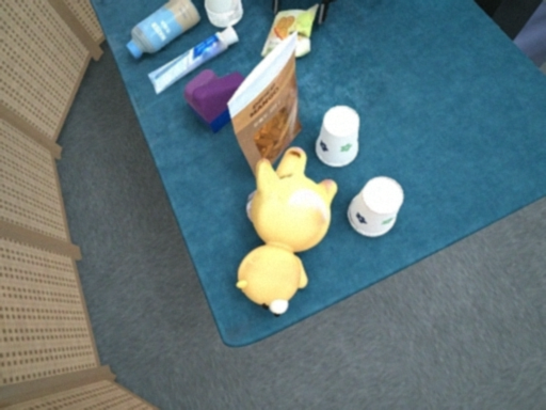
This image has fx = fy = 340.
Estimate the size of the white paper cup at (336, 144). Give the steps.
Actual span ≈ 10.6 cm
Edges: (336, 166), (338, 105)
Span in pixels = √((338 - 336)² + (166 - 105)²) = 61 px
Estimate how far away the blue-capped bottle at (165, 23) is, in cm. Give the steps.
Actual span ≈ 14.5 cm
Edges: (135, 45), (193, 4)
Span in pixels = √((193 - 135)² + (45 - 4)²) = 71 px
Distance = focal length · actual span / span in pixels = 340 · 14.5 / 71 = 69.4 cm
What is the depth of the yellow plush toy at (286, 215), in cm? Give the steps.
Actual span ≈ 23.1 cm
Edges: (264, 308), (303, 150)
Span in pixels = √((303 - 264)² + (308 - 150)²) = 163 px
Distance = focal length · actual span / span in pixels = 340 · 23.1 / 163 = 48.2 cm
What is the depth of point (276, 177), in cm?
49.3
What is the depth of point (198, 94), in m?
0.562
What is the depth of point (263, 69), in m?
0.409
